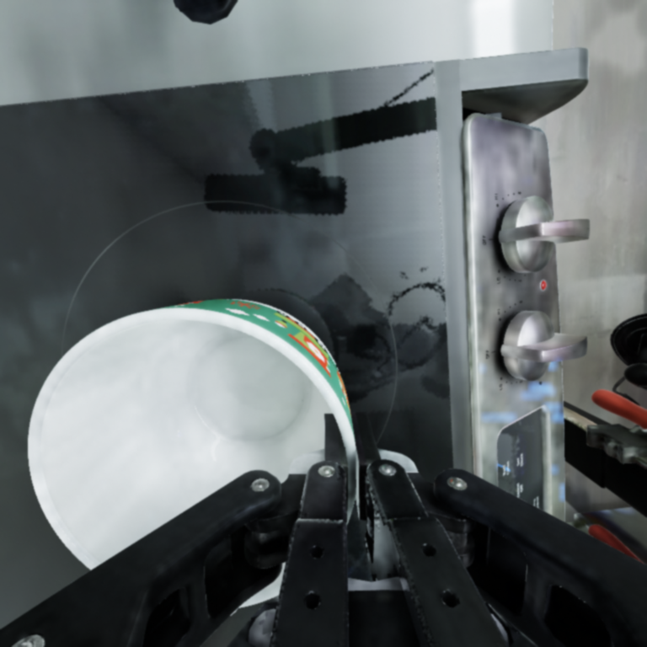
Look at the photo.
Of the spot at pixel x=83, y=205 and the spot at pixel x=105, y=425, the more distant from the viewpoint is the spot at pixel x=83, y=205.
The real-world distance between the spot at pixel x=414, y=325 and the spot at pixel x=471, y=368 is approximately 0.051 meters.
The spot at pixel x=409, y=25 lies at roughly 0.189 meters from the camera.
